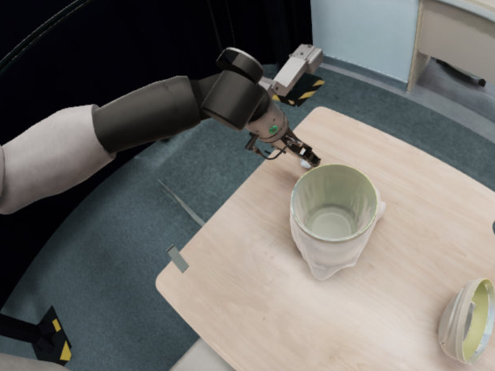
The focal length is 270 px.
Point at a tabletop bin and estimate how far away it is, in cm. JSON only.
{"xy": [347, 218], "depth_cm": 49.2}
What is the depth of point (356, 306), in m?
0.411
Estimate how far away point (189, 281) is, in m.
0.500
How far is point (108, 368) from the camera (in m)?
0.946
